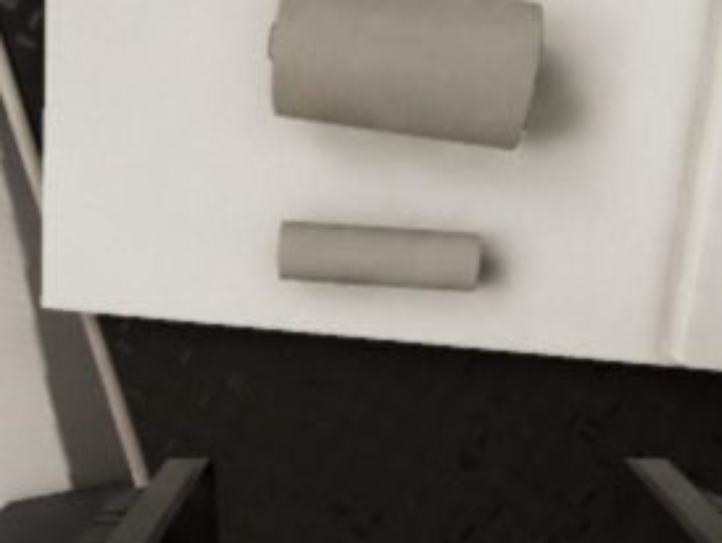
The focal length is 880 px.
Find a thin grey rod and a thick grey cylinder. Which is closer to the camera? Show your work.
Thin grey rod: pixel (415, 249), depth ≈ 21.7 cm
Thick grey cylinder: pixel (399, 32), depth ≈ 18.9 cm
Depths: 18.9 < 21.7
Answer: thick grey cylinder
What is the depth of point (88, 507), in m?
0.717
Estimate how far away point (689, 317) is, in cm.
22.1
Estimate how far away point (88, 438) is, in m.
0.769
